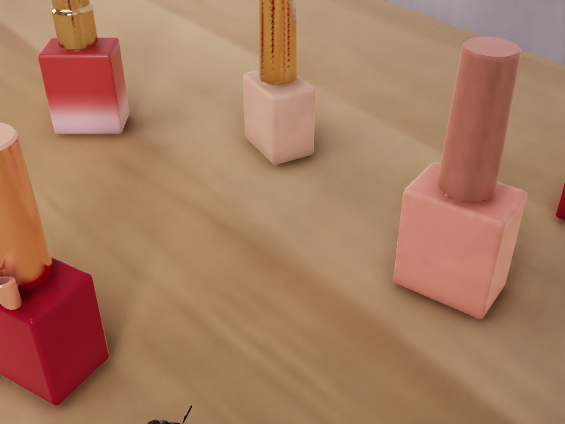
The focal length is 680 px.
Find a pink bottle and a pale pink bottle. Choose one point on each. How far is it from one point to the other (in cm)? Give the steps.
Pink bottle: at (432, 230), depth ≈ 20.7 cm
Pale pink bottle: at (285, 140), depth ≈ 28.6 cm
Offset across the image ≈ 5.7 cm
Depth offset = 28.6 − 20.7 = 7.9 cm
Straight-line distance = √(offset across the image² + depth offset²) = √(5.7² + 7.9²) = 9.7 cm
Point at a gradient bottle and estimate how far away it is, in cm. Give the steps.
Position in the image: (75, 104)
Edge pixels: (78, 49), (91, 133)
Apparent span = √((91 − 78)² + (133 − 49)²) = 85 px
Physical span ≈ 3.9 cm
Depth = focal length × physical span / apparent span = 680 × 3.9 / 85 = 31.2 cm
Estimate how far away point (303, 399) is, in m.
0.189
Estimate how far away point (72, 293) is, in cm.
17.7
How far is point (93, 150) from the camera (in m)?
0.303
